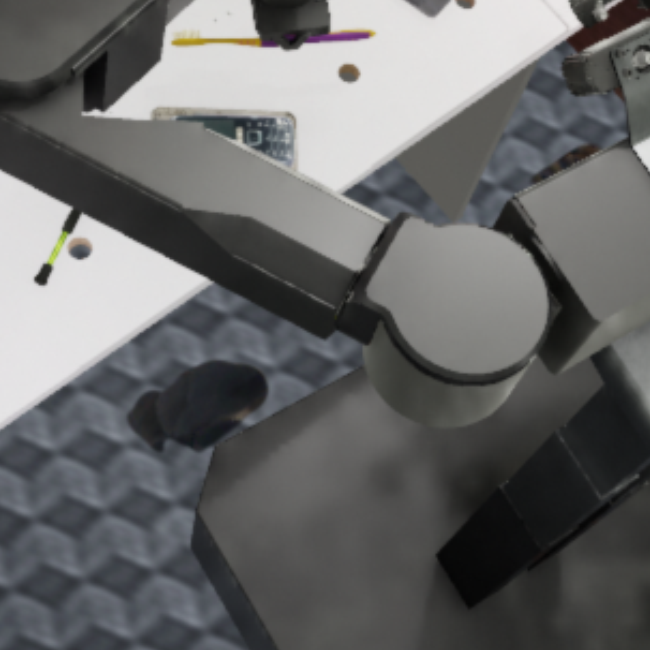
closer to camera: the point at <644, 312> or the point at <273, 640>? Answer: the point at <644, 312>
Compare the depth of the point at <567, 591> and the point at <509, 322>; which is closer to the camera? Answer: the point at <509, 322>
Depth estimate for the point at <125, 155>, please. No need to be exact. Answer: 99 cm
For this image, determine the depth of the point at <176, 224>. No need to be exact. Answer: 99 cm
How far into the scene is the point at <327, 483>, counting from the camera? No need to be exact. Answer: 181 cm
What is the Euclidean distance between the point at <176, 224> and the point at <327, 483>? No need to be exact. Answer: 86 cm
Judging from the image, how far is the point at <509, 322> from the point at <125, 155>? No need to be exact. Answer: 29 cm
